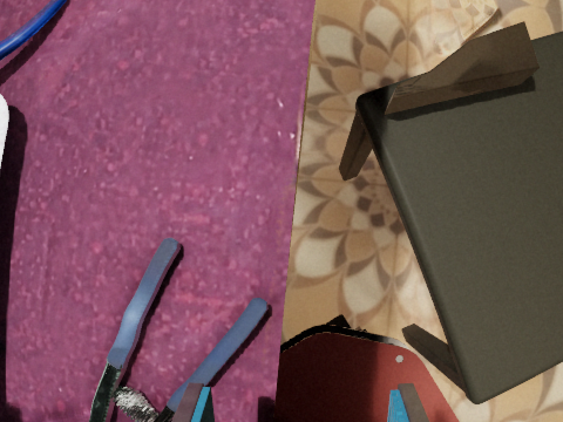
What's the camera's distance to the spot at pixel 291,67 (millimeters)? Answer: 261 millimeters.
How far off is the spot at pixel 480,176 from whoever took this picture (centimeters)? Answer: Estimated at 57.4 centimeters.
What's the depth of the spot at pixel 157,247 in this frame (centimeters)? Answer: The depth is 25.5 centimeters.
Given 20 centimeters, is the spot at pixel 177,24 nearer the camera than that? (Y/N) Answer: N
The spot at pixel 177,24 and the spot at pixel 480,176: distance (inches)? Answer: Looks like 17.6 inches.
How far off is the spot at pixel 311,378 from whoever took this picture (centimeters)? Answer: Roughly 73.0 centimeters.
